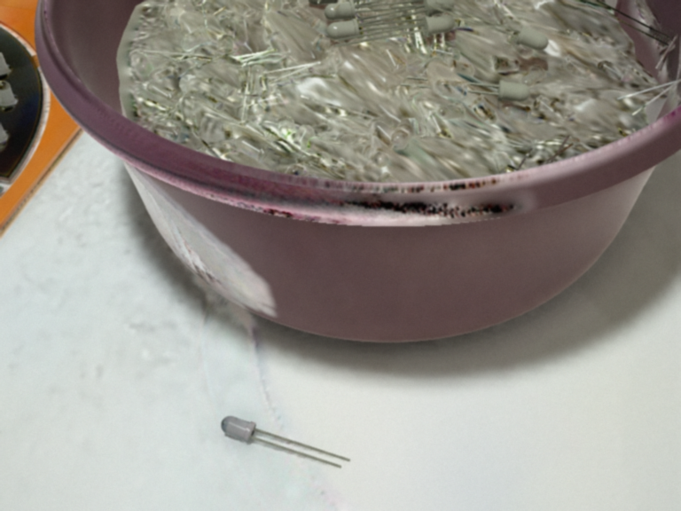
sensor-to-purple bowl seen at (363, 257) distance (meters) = 0.215
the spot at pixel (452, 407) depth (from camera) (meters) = 0.245
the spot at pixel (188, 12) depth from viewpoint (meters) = 0.274
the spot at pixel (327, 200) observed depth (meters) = 0.191
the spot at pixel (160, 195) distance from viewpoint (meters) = 0.233
